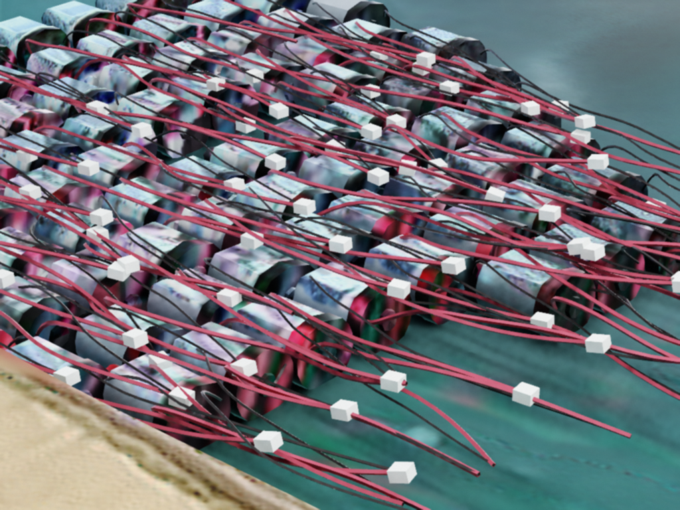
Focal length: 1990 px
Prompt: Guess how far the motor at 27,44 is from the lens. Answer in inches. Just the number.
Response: 22.9

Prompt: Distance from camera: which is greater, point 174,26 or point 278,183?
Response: point 174,26

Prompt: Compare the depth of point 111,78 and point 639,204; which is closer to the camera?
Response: point 639,204

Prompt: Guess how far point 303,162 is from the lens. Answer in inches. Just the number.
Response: 19.6

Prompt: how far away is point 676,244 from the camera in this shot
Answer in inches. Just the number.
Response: 16.7

